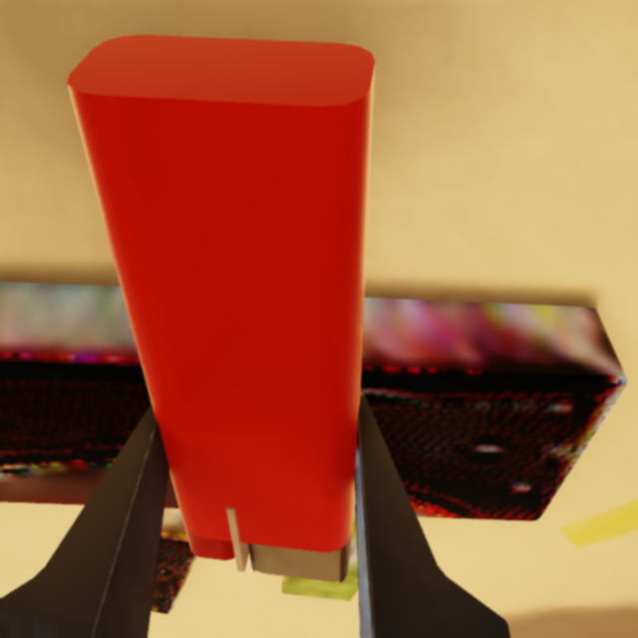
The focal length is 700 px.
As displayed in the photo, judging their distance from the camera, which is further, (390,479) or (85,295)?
(85,295)

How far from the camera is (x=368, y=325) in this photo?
0.141 metres

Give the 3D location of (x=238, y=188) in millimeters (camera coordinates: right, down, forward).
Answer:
(-7, -11, 60)

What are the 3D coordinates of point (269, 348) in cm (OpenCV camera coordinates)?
(-0.5, 0.3, 7.3)

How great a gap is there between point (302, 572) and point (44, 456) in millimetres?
70

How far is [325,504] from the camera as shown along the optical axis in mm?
91

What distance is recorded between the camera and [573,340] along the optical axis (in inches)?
5.57

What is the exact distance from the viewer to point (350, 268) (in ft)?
0.215

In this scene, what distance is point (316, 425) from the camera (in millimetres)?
80

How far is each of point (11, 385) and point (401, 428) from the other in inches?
3.01

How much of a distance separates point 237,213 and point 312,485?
4.1 centimetres

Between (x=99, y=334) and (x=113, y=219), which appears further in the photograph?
(x=99, y=334)

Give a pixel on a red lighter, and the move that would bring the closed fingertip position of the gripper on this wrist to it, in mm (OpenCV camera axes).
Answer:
(251, 216), offset (2, -19, -34)

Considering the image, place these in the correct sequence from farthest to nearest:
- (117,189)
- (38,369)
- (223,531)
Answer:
(38,369) > (223,531) > (117,189)

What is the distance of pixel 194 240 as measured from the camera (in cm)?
6.4

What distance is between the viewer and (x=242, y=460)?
8.7 centimetres

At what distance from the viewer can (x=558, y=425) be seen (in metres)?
0.143

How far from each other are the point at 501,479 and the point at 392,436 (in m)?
0.030
